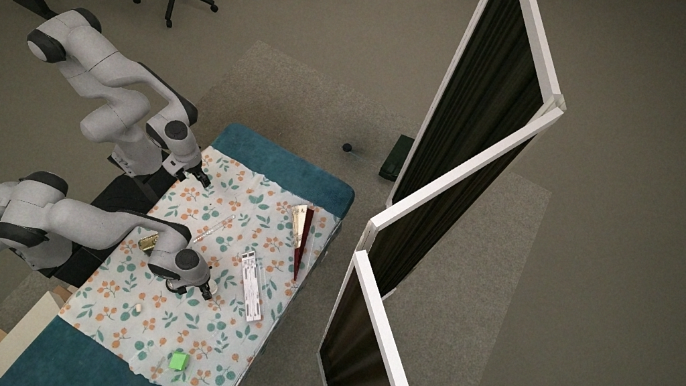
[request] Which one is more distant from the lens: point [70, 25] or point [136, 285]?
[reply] point [136, 285]
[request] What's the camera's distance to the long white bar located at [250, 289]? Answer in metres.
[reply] 1.66 meters
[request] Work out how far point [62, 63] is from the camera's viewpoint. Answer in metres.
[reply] 1.36 meters
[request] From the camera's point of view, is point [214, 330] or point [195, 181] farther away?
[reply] point [195, 181]
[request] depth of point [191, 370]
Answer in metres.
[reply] 1.52 meters
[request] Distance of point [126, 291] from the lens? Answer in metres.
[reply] 1.62 meters
